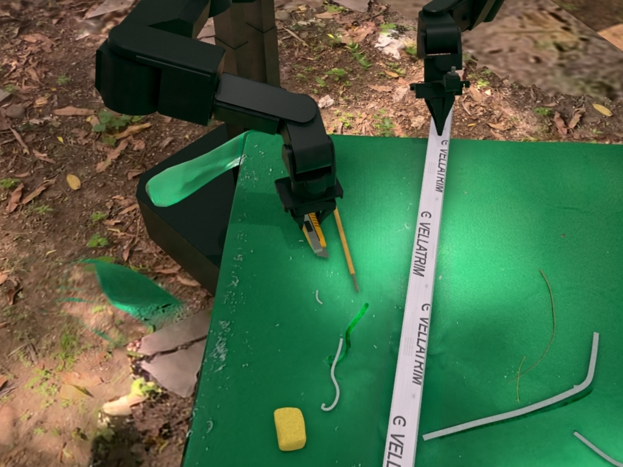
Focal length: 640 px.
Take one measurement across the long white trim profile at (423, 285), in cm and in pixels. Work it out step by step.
Actual span ≈ 4.1 cm
Edges: (408, 284), (433, 287)
Span in pixels = sqrt((433 - 408)^2 + (287 - 284)^2) = 25 px
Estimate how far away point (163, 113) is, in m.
0.964
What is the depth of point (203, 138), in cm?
211.8
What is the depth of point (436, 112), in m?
1.205
